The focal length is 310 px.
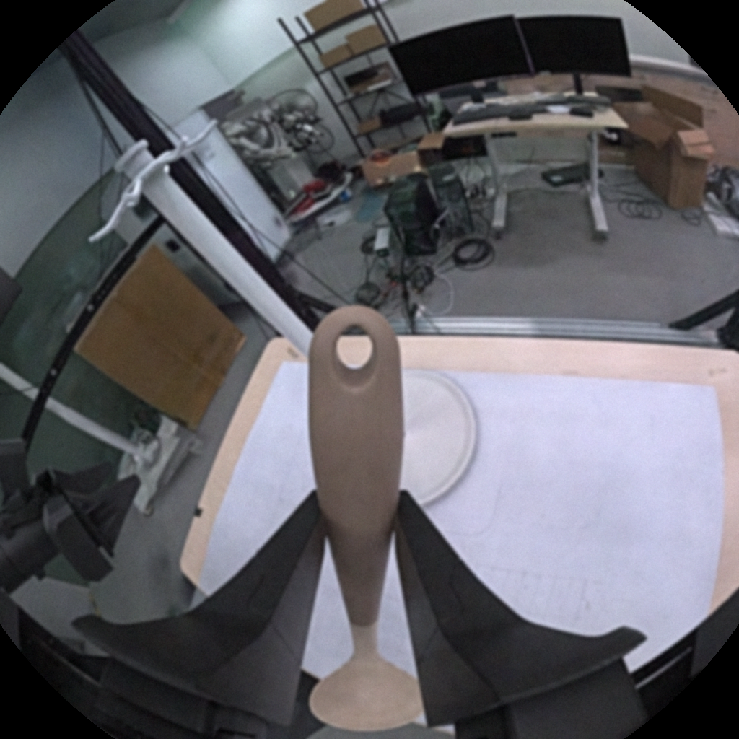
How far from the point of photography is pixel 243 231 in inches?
46.55

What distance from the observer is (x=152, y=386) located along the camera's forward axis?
148.0 cm

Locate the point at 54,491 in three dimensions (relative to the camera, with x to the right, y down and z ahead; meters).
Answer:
(-0.325, 0.125, 0.181)

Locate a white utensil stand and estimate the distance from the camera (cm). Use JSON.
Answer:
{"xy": [297, 333], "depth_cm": 24.1}

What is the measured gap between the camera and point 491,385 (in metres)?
0.417

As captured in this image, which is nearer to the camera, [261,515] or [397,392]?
[397,392]

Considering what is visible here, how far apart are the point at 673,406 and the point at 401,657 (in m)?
0.481

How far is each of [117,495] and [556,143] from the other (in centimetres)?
200.7

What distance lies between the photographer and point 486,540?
1.027ft

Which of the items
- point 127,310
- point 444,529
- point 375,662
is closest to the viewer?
point 375,662

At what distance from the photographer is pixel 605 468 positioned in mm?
287

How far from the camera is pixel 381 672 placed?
0.157 metres

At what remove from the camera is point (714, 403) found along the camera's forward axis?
233 millimetres

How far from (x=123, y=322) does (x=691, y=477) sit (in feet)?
6.954

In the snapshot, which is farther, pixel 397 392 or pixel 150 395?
pixel 150 395

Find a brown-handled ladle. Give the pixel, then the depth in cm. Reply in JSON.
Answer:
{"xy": [351, 430], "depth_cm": 6.8}

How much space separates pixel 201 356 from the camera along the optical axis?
1.712m

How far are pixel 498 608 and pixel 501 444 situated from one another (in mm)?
359

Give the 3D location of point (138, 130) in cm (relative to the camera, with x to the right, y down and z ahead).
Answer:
(-85.7, -88.9, 66.9)
